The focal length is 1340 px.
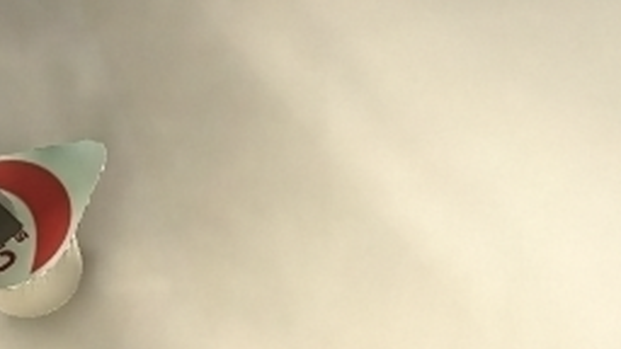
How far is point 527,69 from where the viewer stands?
0.347m

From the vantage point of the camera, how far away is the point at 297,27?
36.0 cm

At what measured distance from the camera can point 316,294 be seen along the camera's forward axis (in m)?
0.320

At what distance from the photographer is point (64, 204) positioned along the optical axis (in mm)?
306

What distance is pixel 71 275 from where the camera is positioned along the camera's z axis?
1.041 ft

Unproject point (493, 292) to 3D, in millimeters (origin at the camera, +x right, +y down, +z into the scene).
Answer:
(44, 28, 315)

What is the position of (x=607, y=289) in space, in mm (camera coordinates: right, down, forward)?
(71, 27, 313)

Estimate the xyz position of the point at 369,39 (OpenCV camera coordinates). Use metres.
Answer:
(0.016, -0.035, 0.356)

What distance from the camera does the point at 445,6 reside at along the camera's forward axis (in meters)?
0.360

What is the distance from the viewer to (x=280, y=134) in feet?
1.127

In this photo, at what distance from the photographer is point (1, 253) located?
0.987ft

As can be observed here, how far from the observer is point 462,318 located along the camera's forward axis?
31.3 cm
